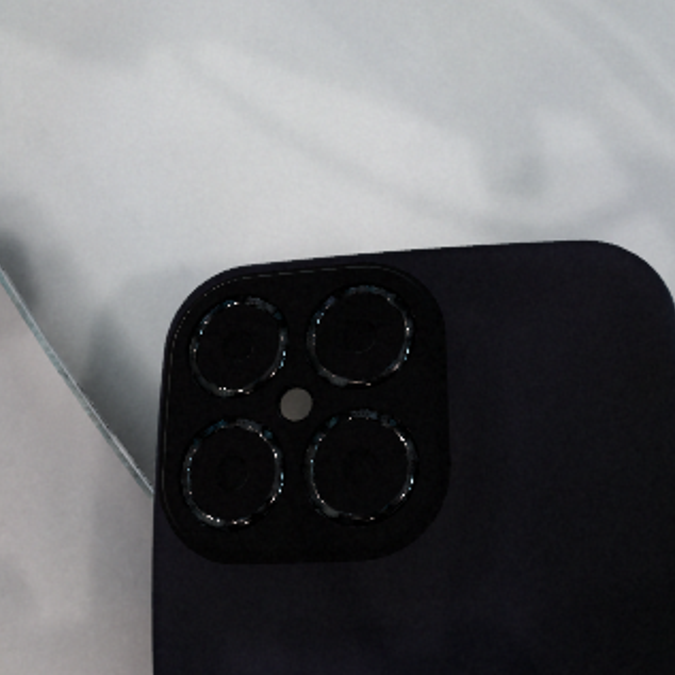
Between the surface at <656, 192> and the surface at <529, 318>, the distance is 11.0 cm.
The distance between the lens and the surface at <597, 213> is 18.9 cm.
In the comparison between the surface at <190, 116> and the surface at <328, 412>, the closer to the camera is the surface at <328, 412>.
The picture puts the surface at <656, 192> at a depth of 19.2 cm.
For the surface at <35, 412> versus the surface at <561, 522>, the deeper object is the surface at <35, 412>.
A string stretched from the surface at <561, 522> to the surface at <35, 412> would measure 10.8 cm.
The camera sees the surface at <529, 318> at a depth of 10.7 cm.
